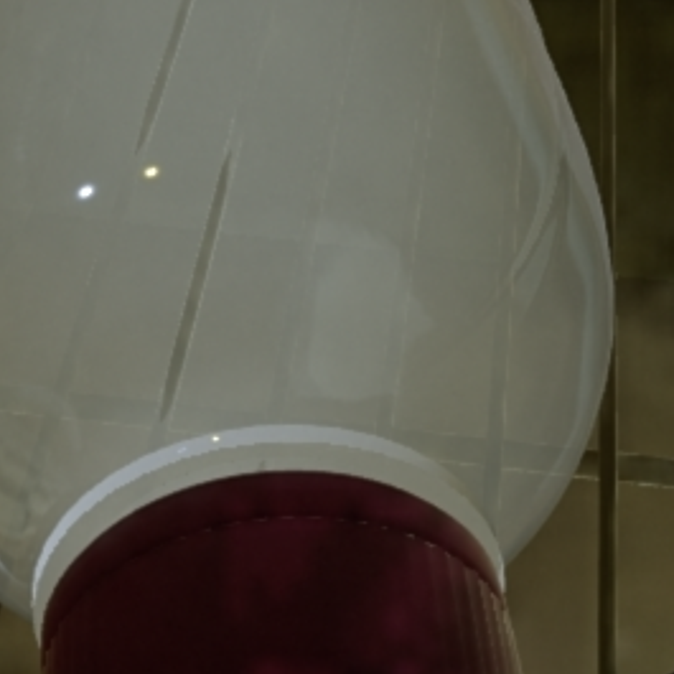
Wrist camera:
Compared with the point at 207,598, the point at 632,265 is farther from the lens by 14.8 cm.
Compared with the point at 359,530, the point at 637,670 is farther from the lens by 17.9 cm.
In this image, the depth of the point at 331,670 is roughly 9.4 cm.
The point at 484,558 has a depth from the camera of 10.9 cm.
The vector from the point at 207,598 to the point at 331,670 has a length of 0.9 cm.
